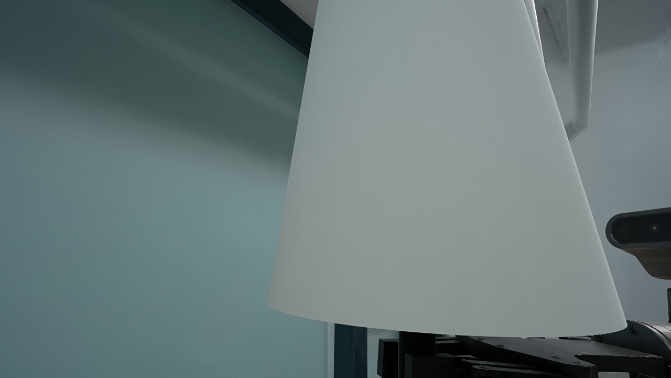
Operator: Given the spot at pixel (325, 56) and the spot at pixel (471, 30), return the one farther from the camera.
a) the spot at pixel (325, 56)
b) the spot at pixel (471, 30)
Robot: a
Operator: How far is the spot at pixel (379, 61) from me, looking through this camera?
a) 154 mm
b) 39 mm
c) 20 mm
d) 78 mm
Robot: a
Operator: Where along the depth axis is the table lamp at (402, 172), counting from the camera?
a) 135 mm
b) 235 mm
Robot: a
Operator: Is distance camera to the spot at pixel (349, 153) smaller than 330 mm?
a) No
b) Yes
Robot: b
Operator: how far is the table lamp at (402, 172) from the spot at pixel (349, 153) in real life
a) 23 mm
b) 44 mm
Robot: a
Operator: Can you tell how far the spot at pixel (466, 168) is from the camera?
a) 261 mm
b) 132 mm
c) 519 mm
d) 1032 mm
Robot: b
